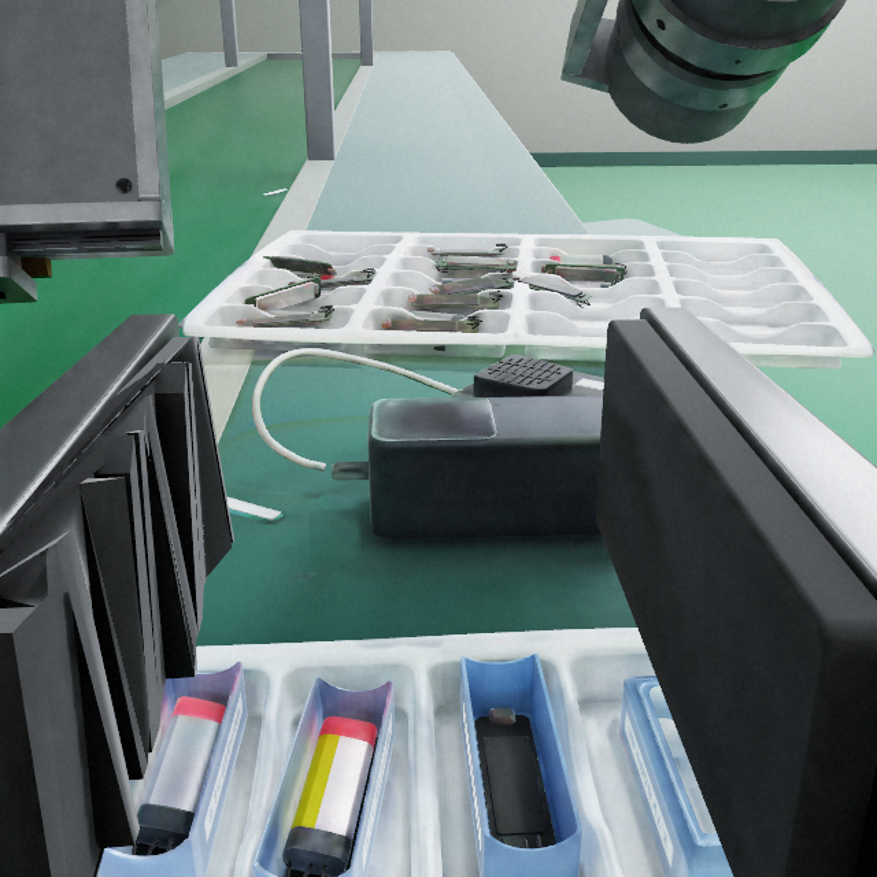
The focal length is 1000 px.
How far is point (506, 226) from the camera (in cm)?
106.6
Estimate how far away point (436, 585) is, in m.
0.425
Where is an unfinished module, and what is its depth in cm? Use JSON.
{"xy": [251, 324], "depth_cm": 71.0}
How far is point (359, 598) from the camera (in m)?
0.417
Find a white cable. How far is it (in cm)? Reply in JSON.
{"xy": [256, 404], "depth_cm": 47.8}
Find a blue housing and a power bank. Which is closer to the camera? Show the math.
Blue housing: at (495, 678), depth ≈ 33.9 cm
Power bank: at (473, 446), depth ≈ 43.9 cm
Compare the depths: 33.9 < 43.9
Closer: blue housing
